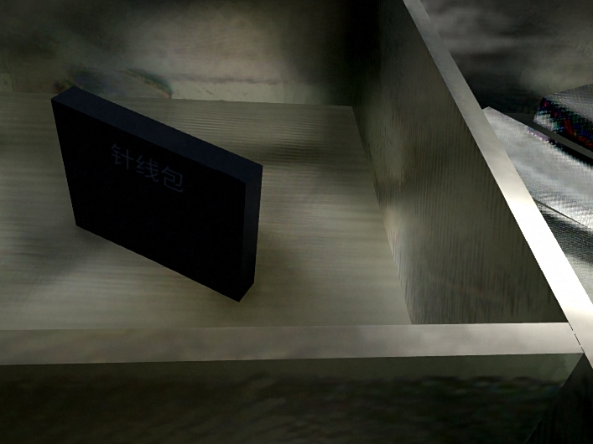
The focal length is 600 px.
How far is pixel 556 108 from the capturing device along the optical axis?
0.256 m

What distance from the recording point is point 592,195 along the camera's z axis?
246mm

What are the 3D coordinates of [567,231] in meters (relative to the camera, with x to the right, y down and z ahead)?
(0.112, 0.004, 0.250)

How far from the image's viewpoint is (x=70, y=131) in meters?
0.201

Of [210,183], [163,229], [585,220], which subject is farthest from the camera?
[585,220]

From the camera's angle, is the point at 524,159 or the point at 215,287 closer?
the point at 215,287

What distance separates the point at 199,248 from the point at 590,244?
15.7 centimetres

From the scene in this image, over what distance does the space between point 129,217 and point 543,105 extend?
177 millimetres

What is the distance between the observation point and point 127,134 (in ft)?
0.621

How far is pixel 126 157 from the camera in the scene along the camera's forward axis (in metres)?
0.196

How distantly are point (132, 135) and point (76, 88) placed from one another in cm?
3.2

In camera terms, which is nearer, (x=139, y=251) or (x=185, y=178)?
(x=185, y=178)

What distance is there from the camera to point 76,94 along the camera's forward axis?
0.200 m

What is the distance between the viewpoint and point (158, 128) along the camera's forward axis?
0.631 ft

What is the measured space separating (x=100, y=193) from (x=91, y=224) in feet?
0.059

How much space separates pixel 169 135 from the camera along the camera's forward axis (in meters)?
0.190

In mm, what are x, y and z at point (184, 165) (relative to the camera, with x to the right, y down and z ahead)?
(-34, -17, 186)
